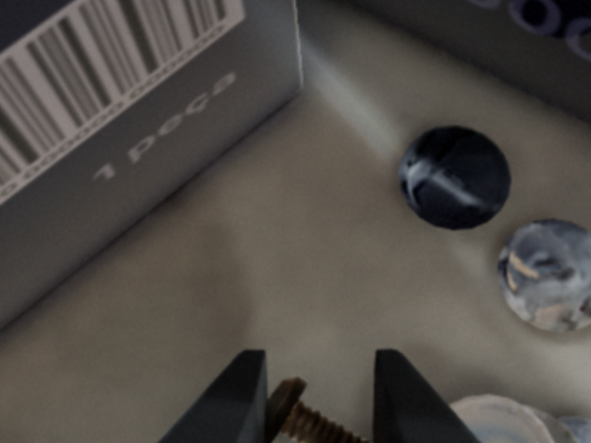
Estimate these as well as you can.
<question>How much space is there between your fingertips and the glossy black disc at x=460, y=158? (Unit: cm)</question>
<answer>6.9</answer>
